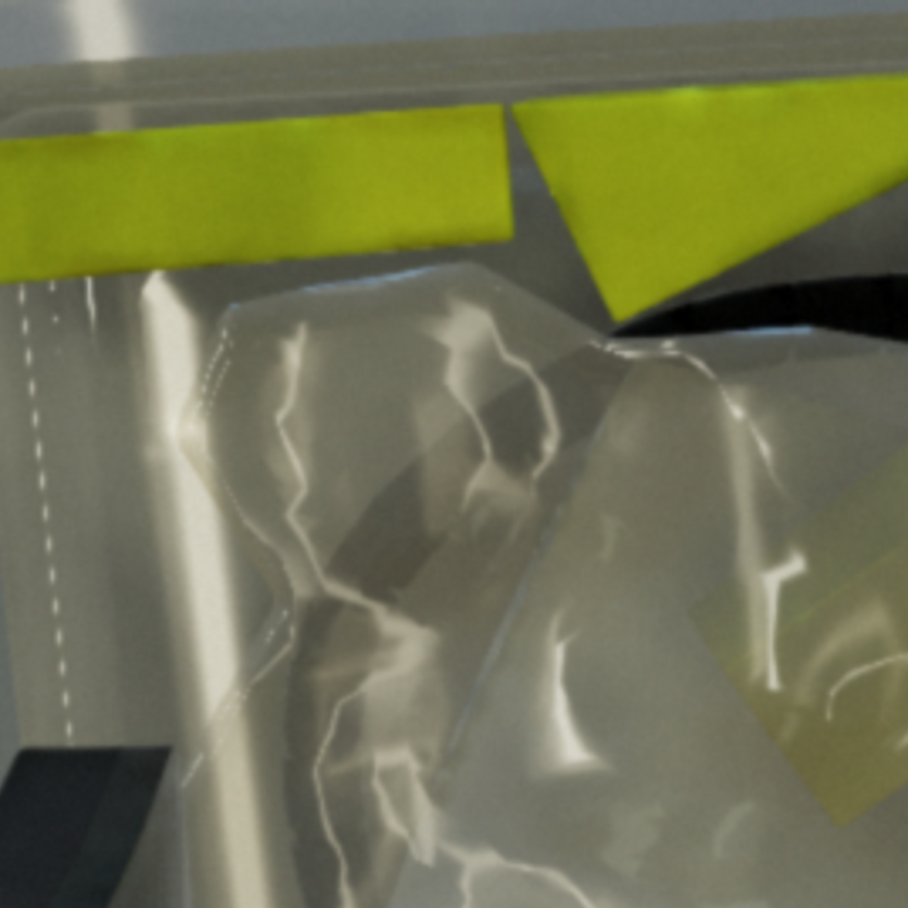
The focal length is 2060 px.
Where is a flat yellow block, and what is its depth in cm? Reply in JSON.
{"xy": [278, 214], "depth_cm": 21.6}
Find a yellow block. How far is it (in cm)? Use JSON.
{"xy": [703, 146], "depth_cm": 21.9}
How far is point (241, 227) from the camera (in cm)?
21.5
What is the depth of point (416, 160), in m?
0.22
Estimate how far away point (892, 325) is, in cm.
25.7
